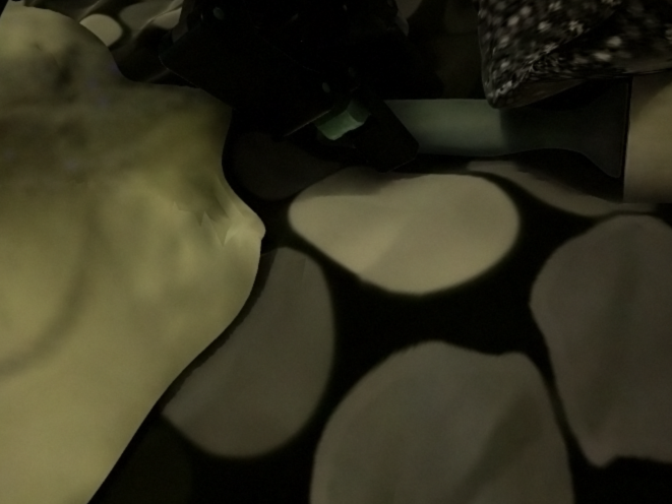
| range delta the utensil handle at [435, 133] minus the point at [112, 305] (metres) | 0.052 |
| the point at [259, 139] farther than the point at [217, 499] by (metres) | 0.082 |
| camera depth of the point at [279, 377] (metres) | 0.257 |
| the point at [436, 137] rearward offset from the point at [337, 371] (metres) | 0.066 |
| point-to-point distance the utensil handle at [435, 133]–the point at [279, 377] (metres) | 0.128 |
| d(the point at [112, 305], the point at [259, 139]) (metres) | 0.101 |
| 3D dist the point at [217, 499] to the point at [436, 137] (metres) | 0.171 |
